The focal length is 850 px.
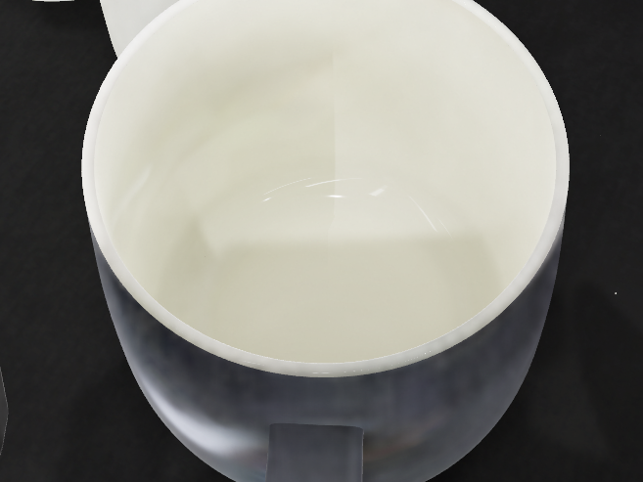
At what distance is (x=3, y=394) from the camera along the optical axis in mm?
122

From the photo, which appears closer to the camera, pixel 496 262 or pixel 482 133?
pixel 482 133

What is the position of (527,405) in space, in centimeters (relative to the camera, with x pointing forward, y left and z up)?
(20.9, -5.0, -4.0)

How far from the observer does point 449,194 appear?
0.214m

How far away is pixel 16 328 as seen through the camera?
219 mm

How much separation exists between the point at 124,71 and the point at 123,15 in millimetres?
70

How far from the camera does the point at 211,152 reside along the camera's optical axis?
0.204m

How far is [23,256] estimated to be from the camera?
22.9 cm

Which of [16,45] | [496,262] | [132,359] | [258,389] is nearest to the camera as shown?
[258,389]

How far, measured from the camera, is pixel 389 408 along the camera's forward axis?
132mm

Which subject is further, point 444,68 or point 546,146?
point 444,68

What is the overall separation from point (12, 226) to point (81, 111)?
0.134ft

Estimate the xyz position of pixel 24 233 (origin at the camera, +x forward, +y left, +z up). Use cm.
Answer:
(23.2, 8.1, 0.2)

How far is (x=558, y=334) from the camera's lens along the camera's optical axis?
0.217 metres

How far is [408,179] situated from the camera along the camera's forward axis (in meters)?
0.220

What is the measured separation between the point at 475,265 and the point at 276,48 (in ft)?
0.246

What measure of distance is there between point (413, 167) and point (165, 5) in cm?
7.2
